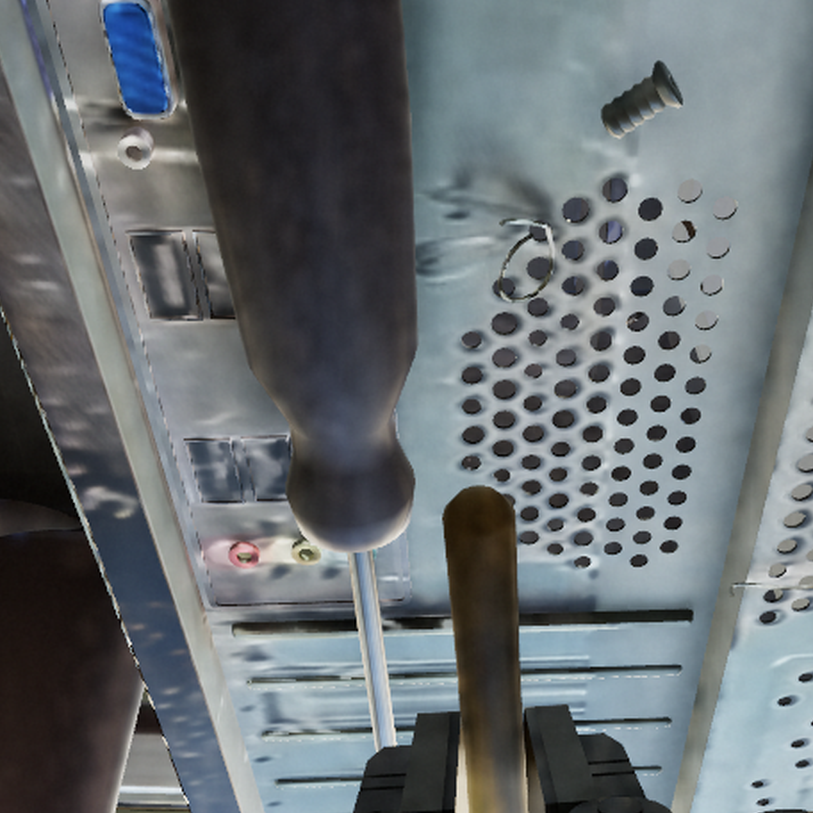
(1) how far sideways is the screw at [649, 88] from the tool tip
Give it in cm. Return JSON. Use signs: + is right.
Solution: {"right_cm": 2.1}
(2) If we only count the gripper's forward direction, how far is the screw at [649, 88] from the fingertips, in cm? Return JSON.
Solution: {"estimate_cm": 0.7}
